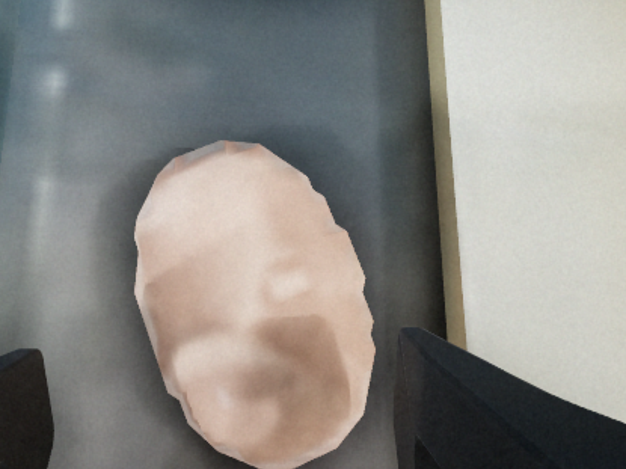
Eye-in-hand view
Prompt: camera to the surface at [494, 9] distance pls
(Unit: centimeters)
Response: around 12.7 centimeters

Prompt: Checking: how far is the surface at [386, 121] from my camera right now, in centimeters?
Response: around 13.3 centimeters

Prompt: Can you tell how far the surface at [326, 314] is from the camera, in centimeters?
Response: around 10.5 centimeters

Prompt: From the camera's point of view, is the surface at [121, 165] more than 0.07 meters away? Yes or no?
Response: yes

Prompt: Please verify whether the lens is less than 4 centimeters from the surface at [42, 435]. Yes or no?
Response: no

